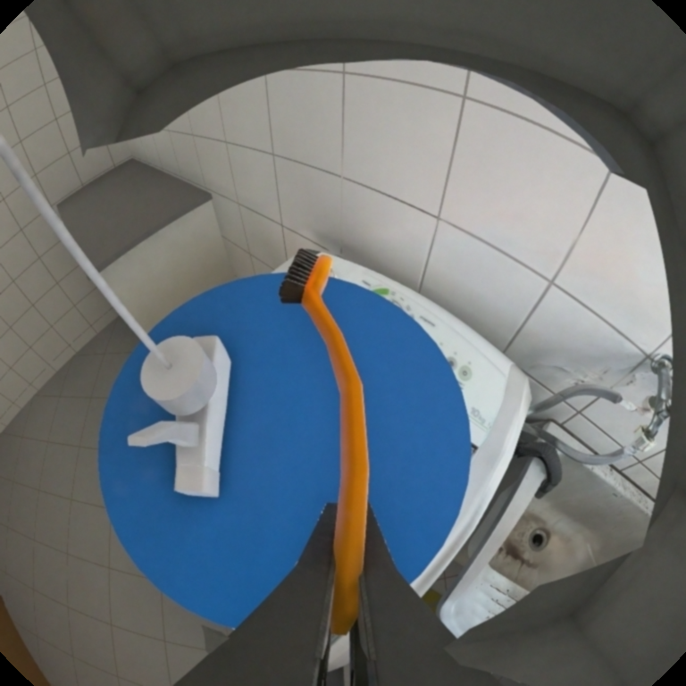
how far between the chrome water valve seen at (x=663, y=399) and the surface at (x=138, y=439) 52.7 cm.
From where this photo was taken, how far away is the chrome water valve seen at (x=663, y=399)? 26.4 cm.
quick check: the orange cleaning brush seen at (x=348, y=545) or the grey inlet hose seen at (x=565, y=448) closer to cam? The orange cleaning brush.
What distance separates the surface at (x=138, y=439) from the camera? 8.8 cm.
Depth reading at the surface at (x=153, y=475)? 13.4 cm.
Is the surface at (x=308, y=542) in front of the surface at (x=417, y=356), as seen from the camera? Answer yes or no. Yes.
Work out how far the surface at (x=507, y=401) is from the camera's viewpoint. 42.4 cm.
